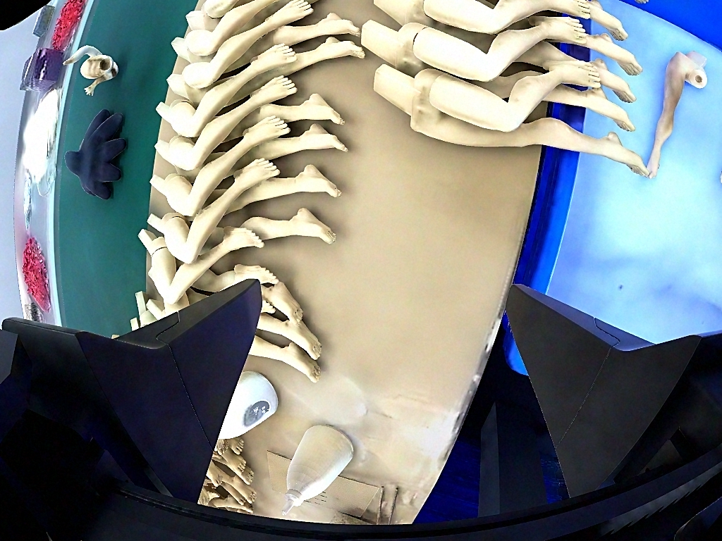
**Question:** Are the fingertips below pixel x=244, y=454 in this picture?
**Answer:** no

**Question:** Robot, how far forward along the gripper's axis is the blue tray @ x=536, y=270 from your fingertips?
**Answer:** 0.115 m

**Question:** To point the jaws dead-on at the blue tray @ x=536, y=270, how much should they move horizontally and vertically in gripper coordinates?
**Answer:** right 0.124 m, down 0.044 m

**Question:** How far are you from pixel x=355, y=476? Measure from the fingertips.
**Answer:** 0.300 m

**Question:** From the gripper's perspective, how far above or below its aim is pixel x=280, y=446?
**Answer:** down 0.274 m

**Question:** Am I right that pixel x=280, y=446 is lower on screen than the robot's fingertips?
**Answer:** yes

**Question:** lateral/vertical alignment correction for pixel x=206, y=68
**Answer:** left 0.132 m, up 0.109 m

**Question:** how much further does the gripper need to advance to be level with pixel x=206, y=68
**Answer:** 0.160 m

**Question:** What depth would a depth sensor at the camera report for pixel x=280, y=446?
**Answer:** 0.343 m

